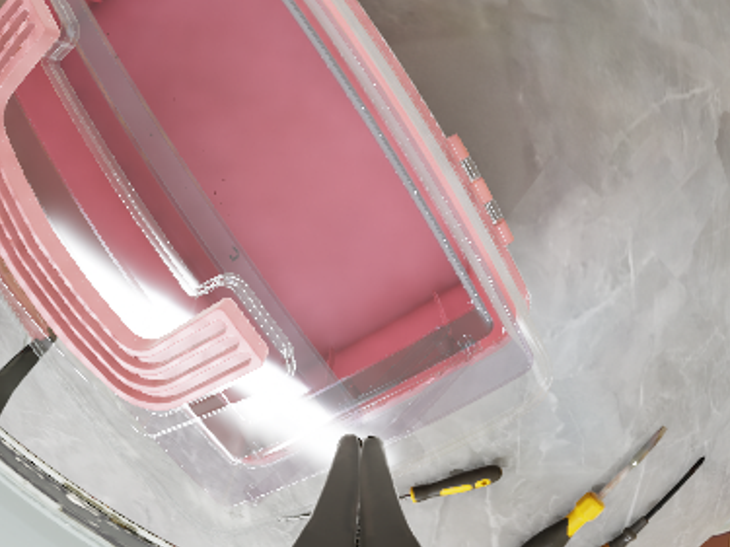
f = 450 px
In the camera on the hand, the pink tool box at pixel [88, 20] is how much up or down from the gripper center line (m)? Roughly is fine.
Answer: Up 0.10 metres.
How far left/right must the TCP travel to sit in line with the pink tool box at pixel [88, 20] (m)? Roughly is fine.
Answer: Left 0.07 metres.
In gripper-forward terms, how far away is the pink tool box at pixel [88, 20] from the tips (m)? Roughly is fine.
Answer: Around 0.04 metres.
